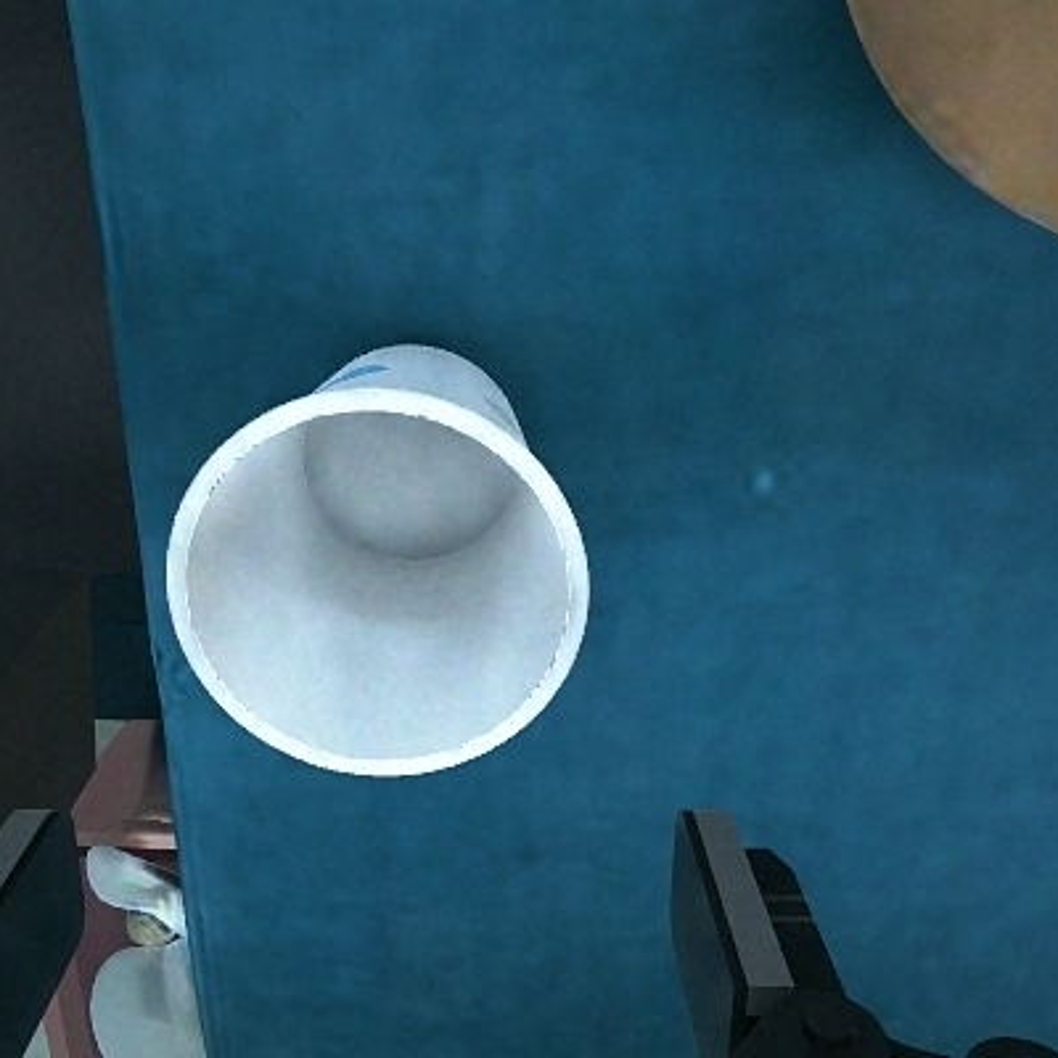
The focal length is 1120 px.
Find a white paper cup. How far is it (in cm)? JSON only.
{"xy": [427, 567], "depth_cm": 27.4}
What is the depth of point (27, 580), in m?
0.667
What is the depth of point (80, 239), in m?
0.806
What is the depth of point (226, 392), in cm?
27.0
